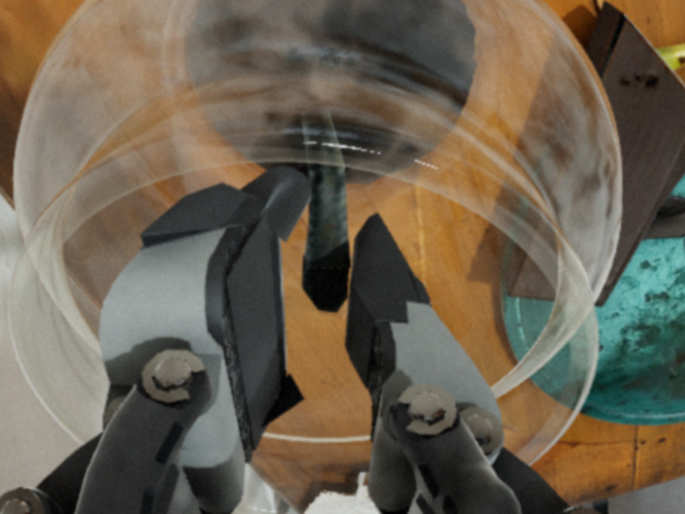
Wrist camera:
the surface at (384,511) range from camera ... 100 millimeters
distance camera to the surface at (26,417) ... 285 millimeters
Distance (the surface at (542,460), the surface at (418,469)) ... 404 millimeters
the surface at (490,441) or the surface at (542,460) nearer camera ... the surface at (490,441)
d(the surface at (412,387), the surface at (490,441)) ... 16 millimeters
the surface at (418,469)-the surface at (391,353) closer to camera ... the surface at (418,469)
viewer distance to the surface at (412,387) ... 84 millimeters
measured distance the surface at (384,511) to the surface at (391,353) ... 31 millimeters
